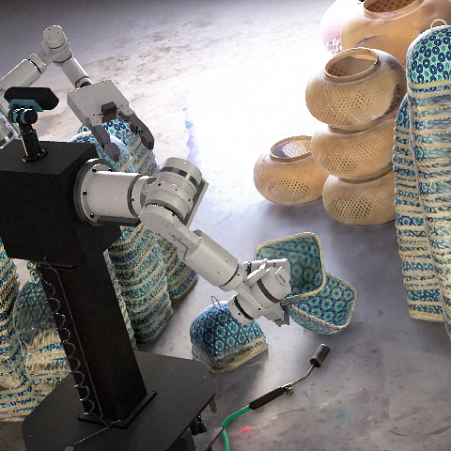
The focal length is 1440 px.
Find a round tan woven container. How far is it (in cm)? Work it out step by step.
Location: (356, 104)
Edge pixels: (356, 48), (356, 130)
Size in pixels = 130 − 48 = 82 px
True size ≈ 30.5 cm
Distance = focal length × true size ÷ size in pixels = 1440 × 30.5 ÷ 82 = 535.6 cm
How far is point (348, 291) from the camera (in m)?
4.749
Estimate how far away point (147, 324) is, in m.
4.873
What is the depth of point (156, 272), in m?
4.876
